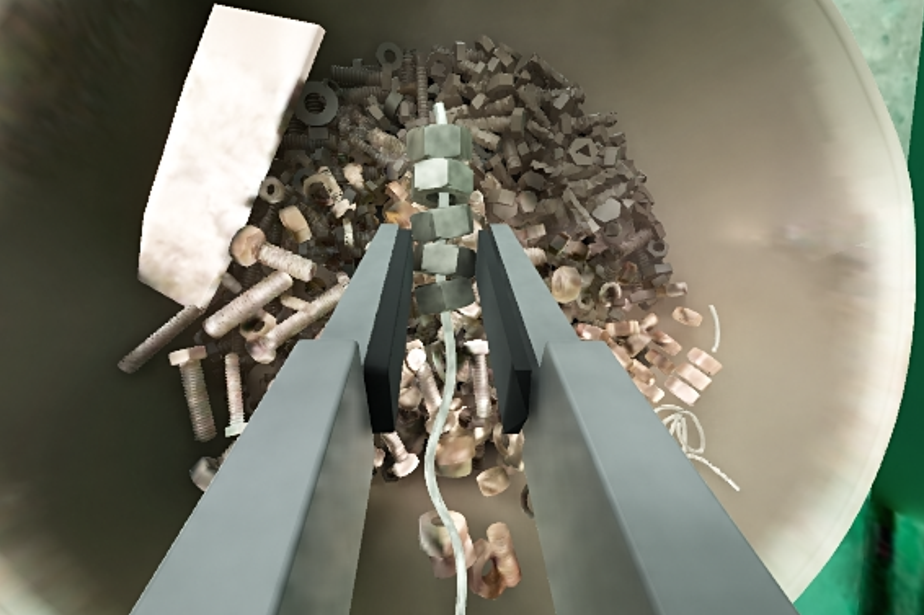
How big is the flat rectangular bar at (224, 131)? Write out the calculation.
Actual span ≈ 12.4 cm
Opposite edges: (162, 293), (270, 15)
Apparent span = √((270 − 162)² + (293 − 15)²) = 298 px
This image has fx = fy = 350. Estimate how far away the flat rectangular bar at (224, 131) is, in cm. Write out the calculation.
Distance from the camera = focal length × actual span / apparent span = 350 × 12.4 / 298 = 14.6 cm
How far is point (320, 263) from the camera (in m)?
0.184
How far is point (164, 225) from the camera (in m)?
0.150
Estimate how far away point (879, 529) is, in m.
0.242
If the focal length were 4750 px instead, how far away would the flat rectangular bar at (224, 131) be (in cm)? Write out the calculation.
Distance from the camera = focal length × actual span / apparent span = 4750 × 12.4 / 298 = 197.7 cm
